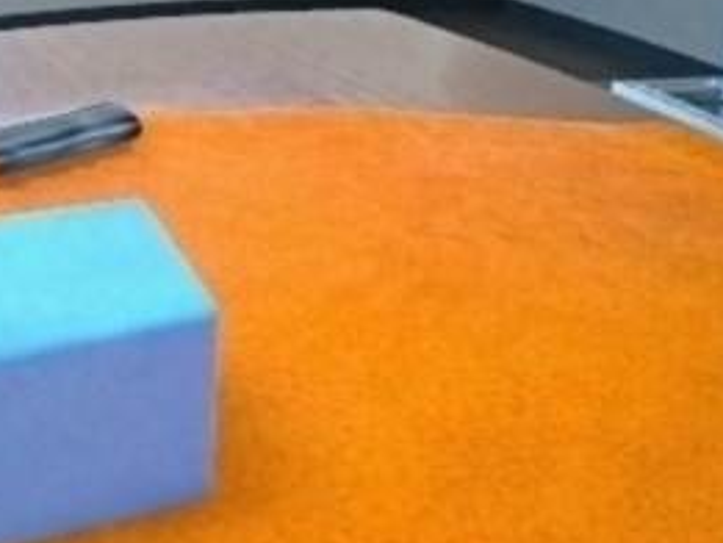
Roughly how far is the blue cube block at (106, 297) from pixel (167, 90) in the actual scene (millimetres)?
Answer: Roughly 176 mm
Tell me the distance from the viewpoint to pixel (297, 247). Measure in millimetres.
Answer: Roughly 151 mm
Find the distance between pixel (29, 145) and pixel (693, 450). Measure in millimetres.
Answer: Roughly 139 mm
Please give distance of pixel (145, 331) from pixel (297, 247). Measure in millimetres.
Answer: Roughly 77 mm
